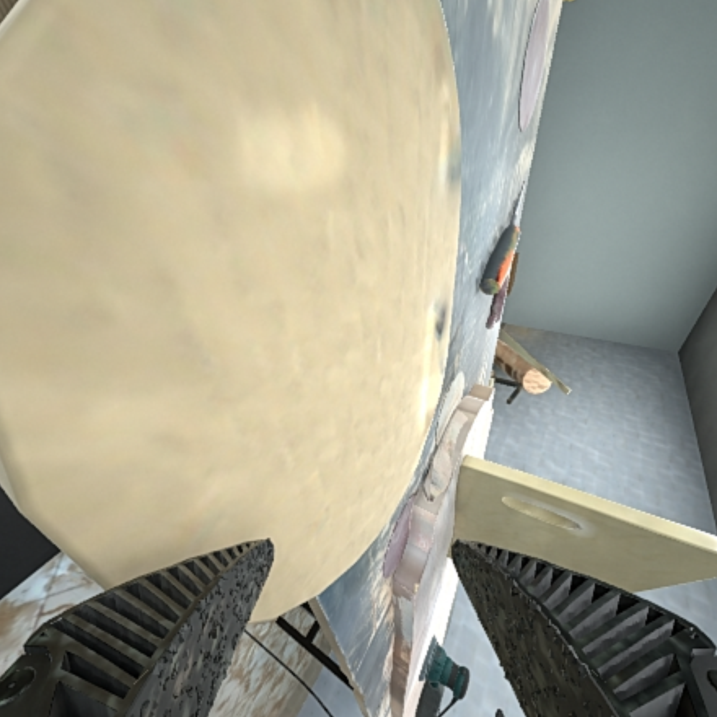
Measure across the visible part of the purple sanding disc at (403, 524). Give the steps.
Physical size ≈ 12.6 cm
Edge pixels: (386, 578), (415, 489)
Size in the image = sqrt((415 - 386)^2 + (578 - 489)^2) = 94 px
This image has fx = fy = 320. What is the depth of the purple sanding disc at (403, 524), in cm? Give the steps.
Distance = focal length * physical size / size in the image = 320 * 12.6 / 94 = 42.9 cm
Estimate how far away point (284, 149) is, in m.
0.098
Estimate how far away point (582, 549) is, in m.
0.450
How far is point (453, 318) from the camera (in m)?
0.394
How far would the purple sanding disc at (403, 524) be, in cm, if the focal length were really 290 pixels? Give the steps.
Distance = focal length * physical size / size in the image = 290 * 12.6 / 94 = 38.9 cm
